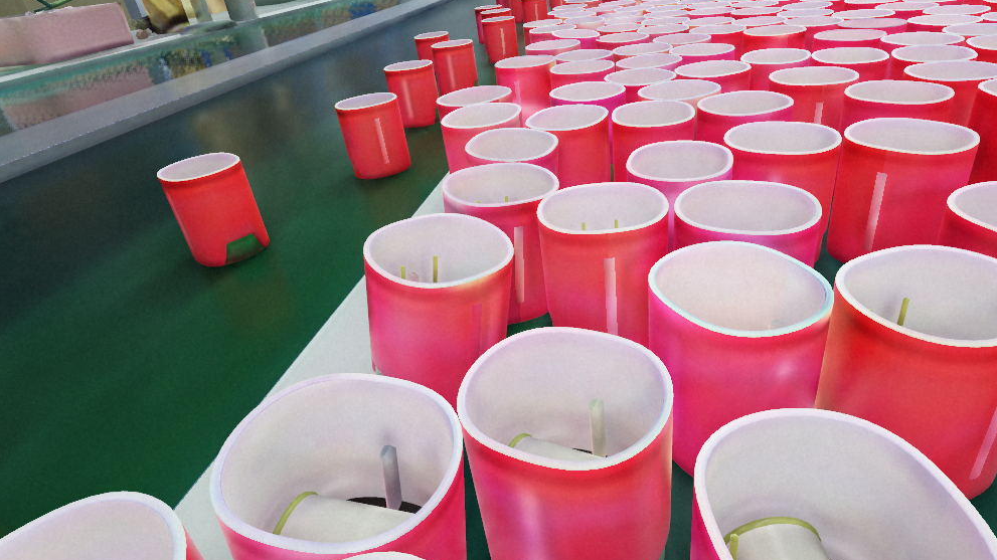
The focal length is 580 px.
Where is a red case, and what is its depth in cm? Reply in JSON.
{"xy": [233, 214], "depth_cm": 21.7}
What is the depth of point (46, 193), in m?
0.328
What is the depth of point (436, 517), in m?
0.067
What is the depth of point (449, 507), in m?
0.070
